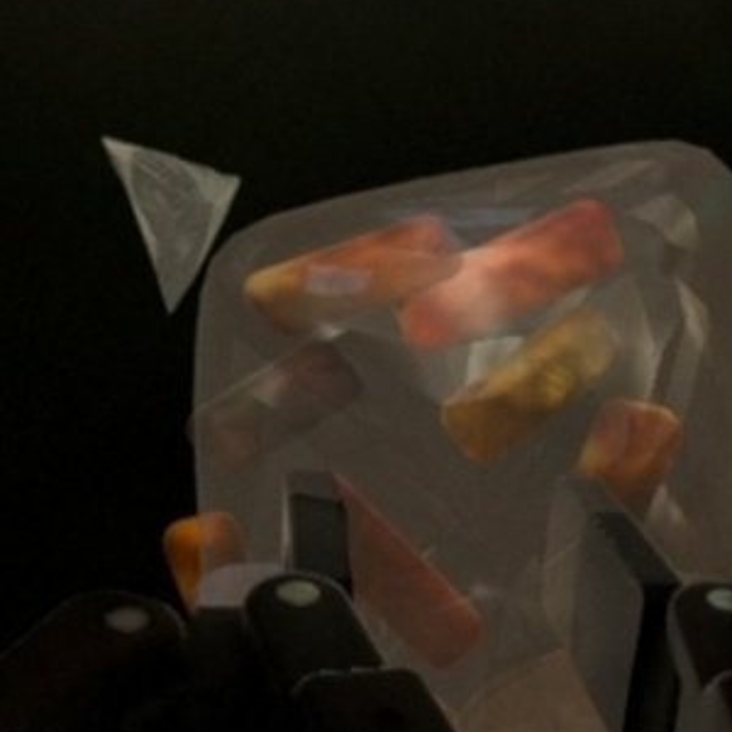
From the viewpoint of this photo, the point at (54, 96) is 13 inches away.
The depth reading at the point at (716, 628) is 5 inches.
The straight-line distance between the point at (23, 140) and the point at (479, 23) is 5 inches.
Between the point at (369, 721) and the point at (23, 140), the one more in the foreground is the point at (369, 721).
